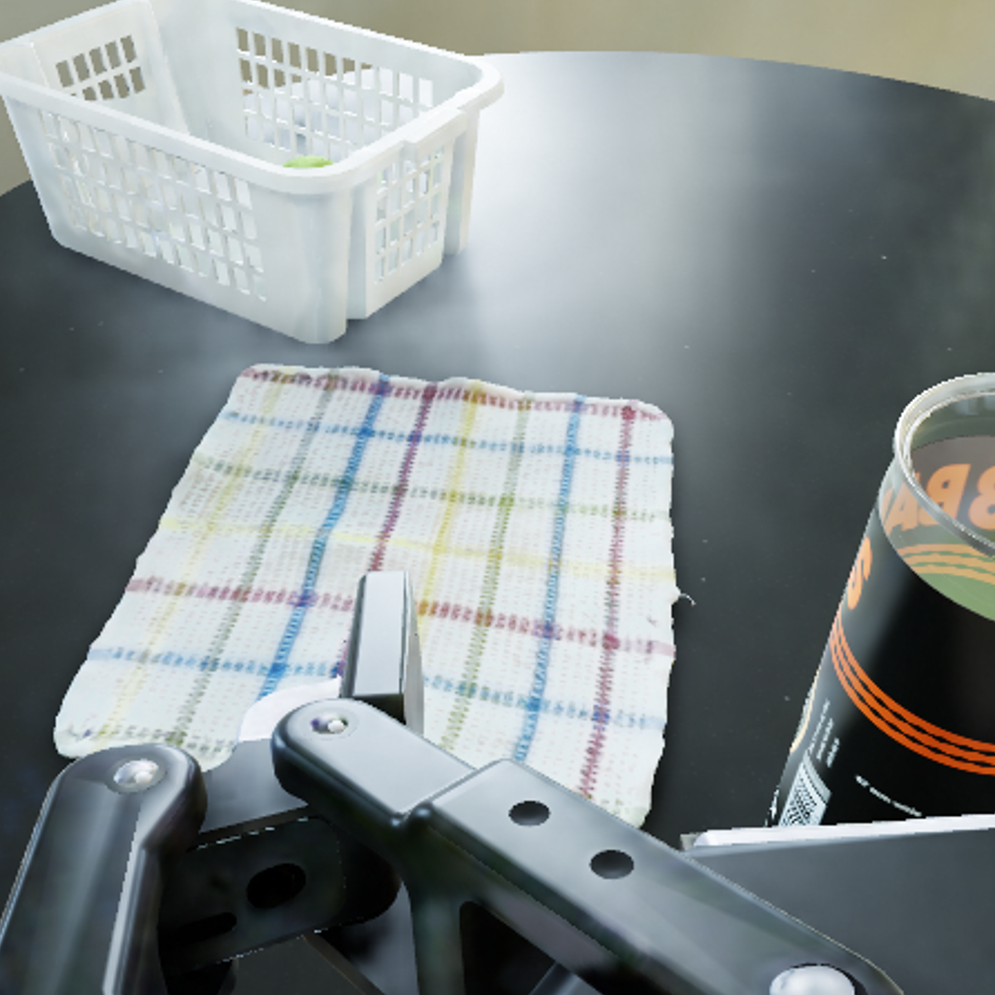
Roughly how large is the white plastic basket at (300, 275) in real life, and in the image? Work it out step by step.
Real span: about 29.0 cm
Opposite edges: (2, 97), (470, 221)
Span in pixels = sqrt((470 - 2)^2 + (221 - 97)^2) = 484 px
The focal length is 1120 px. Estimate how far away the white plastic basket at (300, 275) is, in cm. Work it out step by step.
Depth = focal length * real span / span in pixels = 1120 * 29.0 / 484 = 67.1 cm
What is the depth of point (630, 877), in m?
0.083
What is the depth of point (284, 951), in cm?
39.8
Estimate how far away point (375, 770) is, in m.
0.104
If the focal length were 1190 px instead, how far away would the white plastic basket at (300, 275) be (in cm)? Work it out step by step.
Depth = focal length * real span / span in pixels = 1190 * 29.0 / 484 = 71.3 cm
